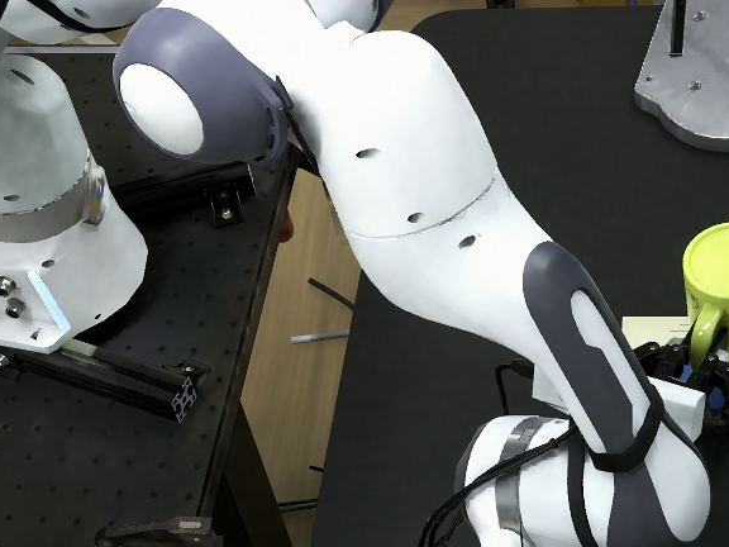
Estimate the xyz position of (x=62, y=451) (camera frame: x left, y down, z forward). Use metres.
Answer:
(0.257, 0.151, 1.631)

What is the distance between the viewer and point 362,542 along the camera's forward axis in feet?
5.533

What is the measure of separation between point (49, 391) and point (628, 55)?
28.40 inches

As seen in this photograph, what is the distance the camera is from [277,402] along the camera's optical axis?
9.034ft

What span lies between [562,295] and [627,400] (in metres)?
0.092

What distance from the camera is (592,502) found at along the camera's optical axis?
1312mm

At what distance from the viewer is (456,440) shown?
1738mm

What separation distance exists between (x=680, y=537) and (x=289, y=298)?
160.1 centimetres

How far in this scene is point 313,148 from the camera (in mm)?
1226

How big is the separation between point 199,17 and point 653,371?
1.920 feet

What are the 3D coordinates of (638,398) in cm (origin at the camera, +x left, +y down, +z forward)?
(-18.4, 8.4, 129.2)

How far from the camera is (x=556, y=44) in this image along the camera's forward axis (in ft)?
6.669

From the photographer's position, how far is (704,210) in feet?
6.092

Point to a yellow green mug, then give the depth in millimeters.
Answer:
(718,275), 1597 millimeters

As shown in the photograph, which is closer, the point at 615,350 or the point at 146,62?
the point at 146,62

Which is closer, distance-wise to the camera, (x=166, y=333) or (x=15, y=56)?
(x=15, y=56)

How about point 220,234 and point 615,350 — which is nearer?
point 615,350

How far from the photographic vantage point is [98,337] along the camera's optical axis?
1.706 metres
